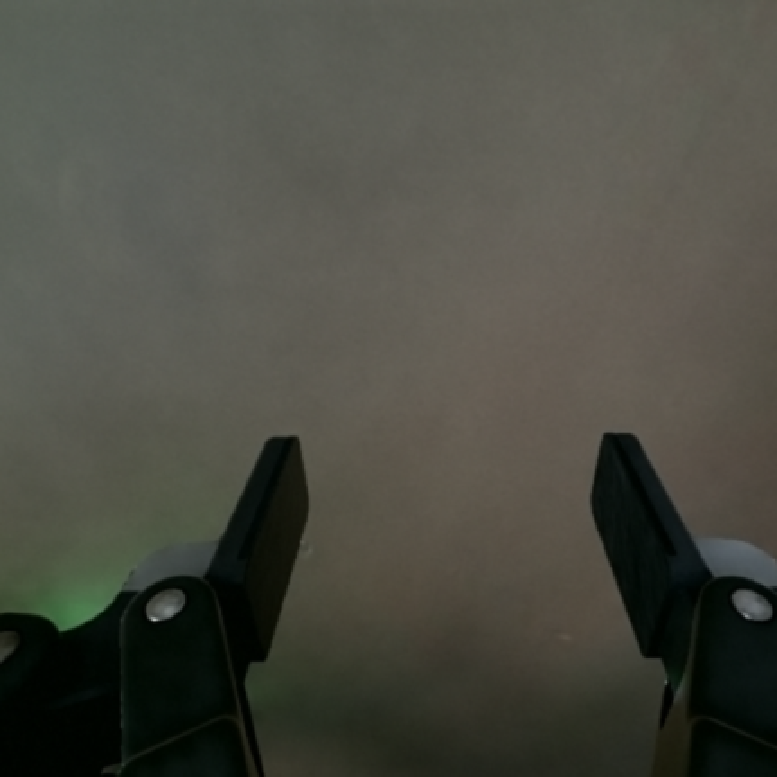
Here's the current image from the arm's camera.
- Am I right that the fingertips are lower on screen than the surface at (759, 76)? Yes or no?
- Yes.
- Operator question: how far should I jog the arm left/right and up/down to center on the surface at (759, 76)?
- Move 140 mm right and 73 mm up to align with the surface at (759, 76).
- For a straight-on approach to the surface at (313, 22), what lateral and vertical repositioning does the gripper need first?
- 54 mm left and 92 mm up should do it.
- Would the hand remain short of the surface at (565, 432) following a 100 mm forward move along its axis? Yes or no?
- Yes.
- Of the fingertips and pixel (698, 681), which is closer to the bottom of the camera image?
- Pixel (698, 681) is closer to the bottom edge than the fingertips.
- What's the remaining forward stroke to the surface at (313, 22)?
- The surface at (313, 22): 172 mm.
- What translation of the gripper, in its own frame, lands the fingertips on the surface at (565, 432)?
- The fingertips will meet the surface at (565, 432) after a gripper-frame move of 77 mm right, 117 mm down and 173 mm forward.
